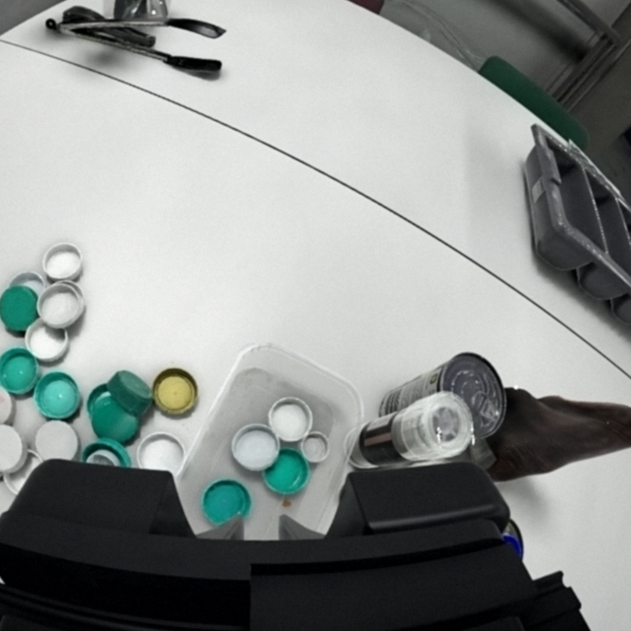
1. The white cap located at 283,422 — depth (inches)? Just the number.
14
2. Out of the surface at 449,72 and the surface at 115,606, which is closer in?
surface at 115,606
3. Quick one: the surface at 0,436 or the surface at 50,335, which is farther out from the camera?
surface at 50,335
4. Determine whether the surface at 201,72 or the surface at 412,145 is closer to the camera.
surface at 201,72
